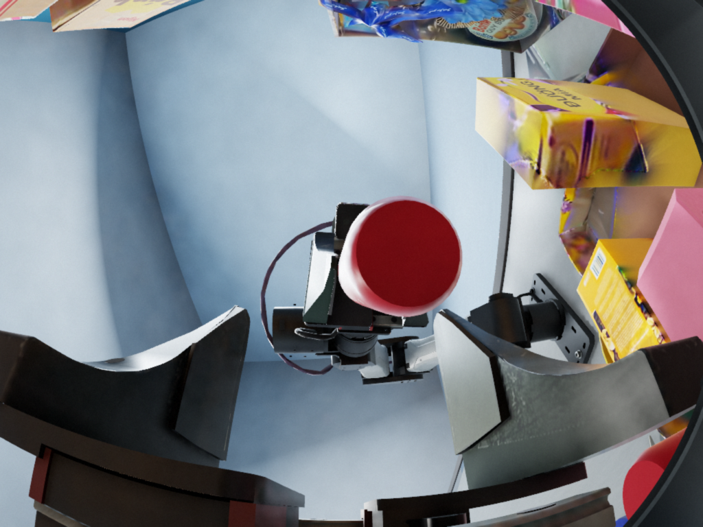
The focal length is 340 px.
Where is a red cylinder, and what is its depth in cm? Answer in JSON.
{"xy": [425, 265], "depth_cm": 14.8}
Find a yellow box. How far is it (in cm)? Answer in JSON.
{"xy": [522, 113], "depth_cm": 16.7}
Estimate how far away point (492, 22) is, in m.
0.395
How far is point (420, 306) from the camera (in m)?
0.147
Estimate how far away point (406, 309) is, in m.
0.148
